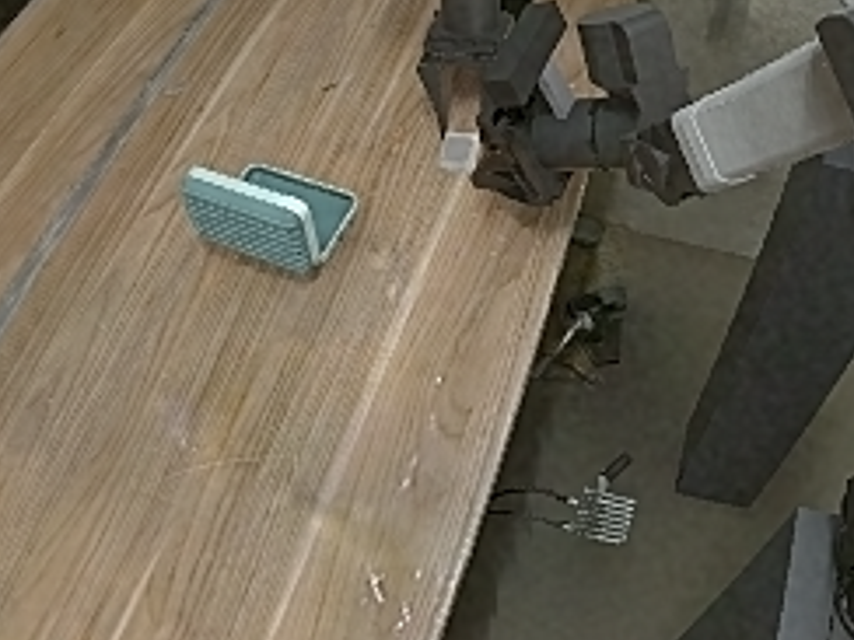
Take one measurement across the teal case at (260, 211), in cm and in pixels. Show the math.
Physical span ≈ 14.6 cm
Opposite edges: (182, 185), (342, 238)
Span in pixels = √((342 − 182)² + (238 − 185)²) = 169 px
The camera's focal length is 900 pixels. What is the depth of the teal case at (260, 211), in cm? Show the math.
Depth = focal length × physical span / span in pixels = 900 × 14.6 / 169 = 77.8 cm
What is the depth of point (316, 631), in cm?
58.4
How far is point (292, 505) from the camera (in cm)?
64.7
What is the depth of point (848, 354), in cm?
103.8
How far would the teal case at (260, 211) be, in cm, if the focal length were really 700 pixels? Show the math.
Depth = focal length × physical span / span in pixels = 700 × 14.6 / 169 = 60.5 cm
